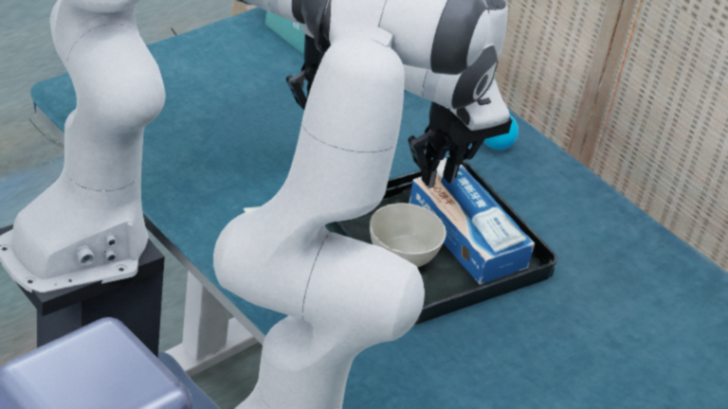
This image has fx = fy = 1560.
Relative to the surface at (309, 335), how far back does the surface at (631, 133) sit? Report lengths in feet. ~3.5 feet.
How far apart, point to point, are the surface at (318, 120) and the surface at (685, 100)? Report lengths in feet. ~4.1 feet.
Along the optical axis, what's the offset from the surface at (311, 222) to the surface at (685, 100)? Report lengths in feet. ~3.4 feet.
